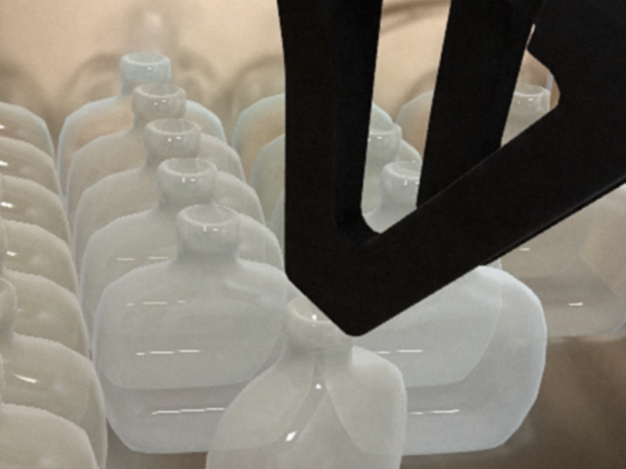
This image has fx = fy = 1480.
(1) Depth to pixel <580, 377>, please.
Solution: 306 mm.
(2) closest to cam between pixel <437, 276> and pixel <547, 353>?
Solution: I'd say pixel <437, 276>.
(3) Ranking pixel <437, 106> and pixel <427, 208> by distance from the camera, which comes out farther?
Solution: That would be pixel <437, 106>.
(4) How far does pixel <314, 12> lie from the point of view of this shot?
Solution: Approximately 180 mm.
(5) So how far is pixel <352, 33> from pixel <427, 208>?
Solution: Best guess: 24 mm.
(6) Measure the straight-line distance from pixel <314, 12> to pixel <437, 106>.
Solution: Estimated: 51 mm.
